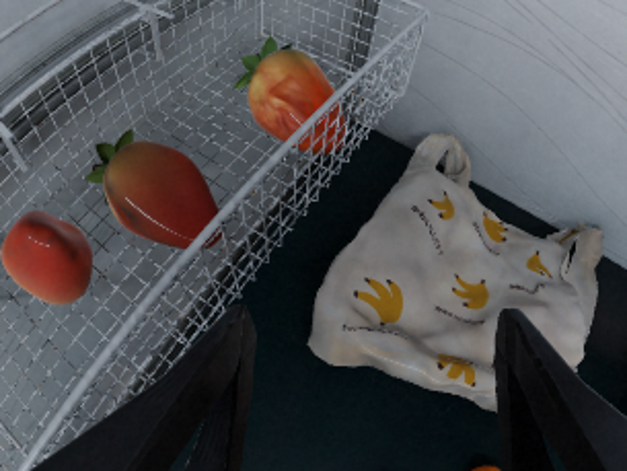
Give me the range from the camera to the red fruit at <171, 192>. Approx. 0.208 m
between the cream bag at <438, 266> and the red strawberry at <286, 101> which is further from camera The cream bag
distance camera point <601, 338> Approx. 0.544 m
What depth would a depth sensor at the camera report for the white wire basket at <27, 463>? Approx. 0.099 m
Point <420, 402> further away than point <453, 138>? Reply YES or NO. NO
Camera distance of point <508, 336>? Approx. 0.089 m
